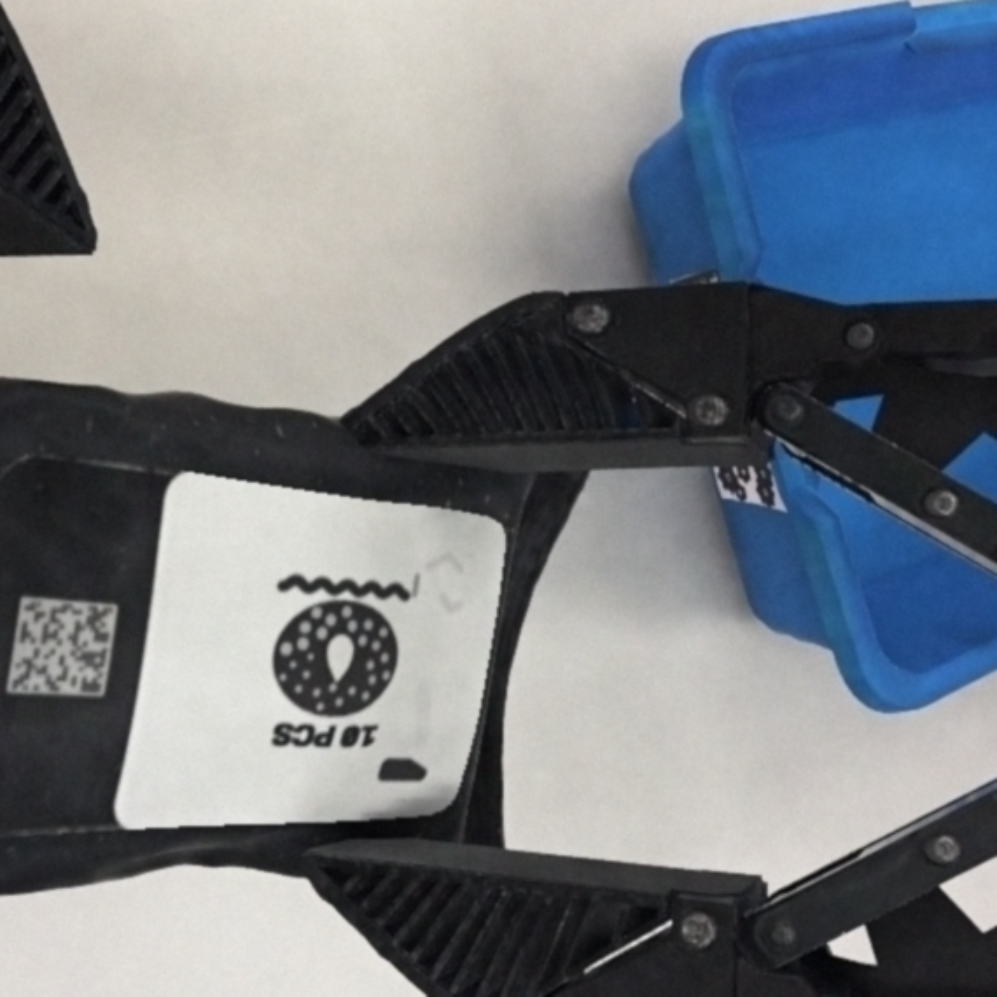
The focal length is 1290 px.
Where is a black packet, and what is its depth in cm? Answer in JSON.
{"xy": [165, 709], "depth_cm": 19.0}
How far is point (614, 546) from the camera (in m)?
0.479
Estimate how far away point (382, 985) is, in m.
0.417
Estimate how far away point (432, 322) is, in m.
0.447
